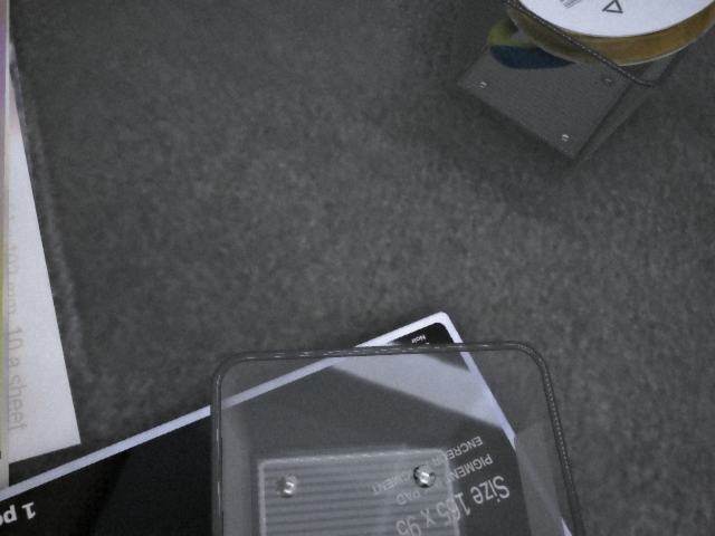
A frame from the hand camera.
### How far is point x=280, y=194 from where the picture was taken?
35.2 cm

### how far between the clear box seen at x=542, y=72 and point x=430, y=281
10.8 cm

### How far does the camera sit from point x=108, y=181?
34.2 cm

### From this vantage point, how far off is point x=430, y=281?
34.2 cm

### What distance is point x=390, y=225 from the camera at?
35.3 cm

